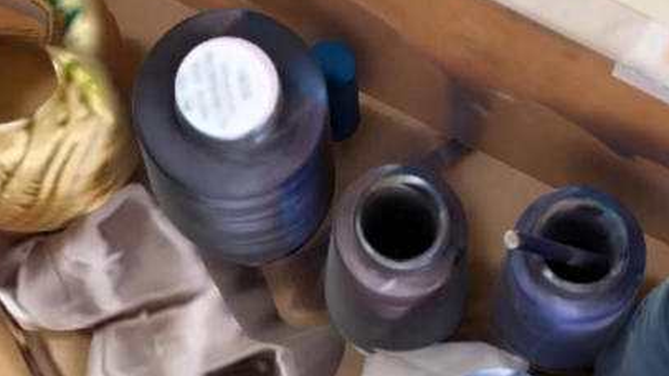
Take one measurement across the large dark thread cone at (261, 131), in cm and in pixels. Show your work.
Physical size ~ 6.1 cm
Edges: (145, 161), (328, 115)
Size in pixels = sqrt((328 - 145)**2 + (161 - 115)**2) = 189 px
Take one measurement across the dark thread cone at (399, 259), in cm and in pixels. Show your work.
Physical size ~ 4.9 cm
Edges: (327, 259), (469, 259)
Size in pixels = 469 - 327 = 142 px
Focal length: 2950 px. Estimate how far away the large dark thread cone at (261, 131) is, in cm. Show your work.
Depth = focal length * physical size / size in pixels = 2950 * 6.1 / 189 = 95.2 cm
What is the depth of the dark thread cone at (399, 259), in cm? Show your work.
Depth = focal length * physical size / size in pixels = 2950 * 4.9 / 142 = 101.8 cm
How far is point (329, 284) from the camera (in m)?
1.022
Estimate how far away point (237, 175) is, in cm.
95.6
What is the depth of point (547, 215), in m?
0.956
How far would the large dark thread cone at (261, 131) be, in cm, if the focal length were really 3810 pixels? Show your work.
Depth = focal length * physical size / size in pixels = 3810 * 6.1 / 189 = 123.0 cm
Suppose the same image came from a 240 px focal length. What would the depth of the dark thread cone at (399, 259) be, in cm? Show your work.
Depth = focal length * physical size / size in pixels = 240 * 4.9 / 142 = 8.3 cm
